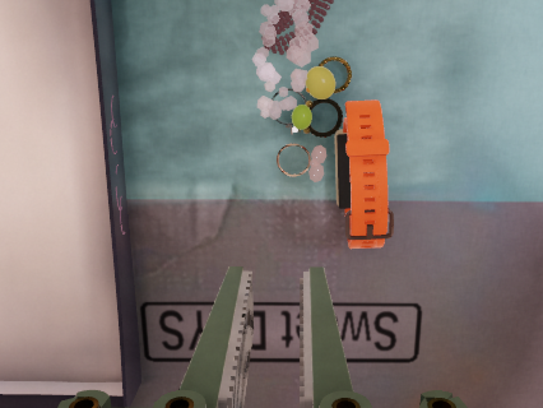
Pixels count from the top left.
What would the yellow jewelry @ (x=324, y=79) measure tip to tip?
0.025 m.

How wide is the yellow jewelry @ (x=324, y=79), so I know how far to open the claw?
0.018 m.

Guess how far the orange smartwatch is from the lens.
0.293 m.

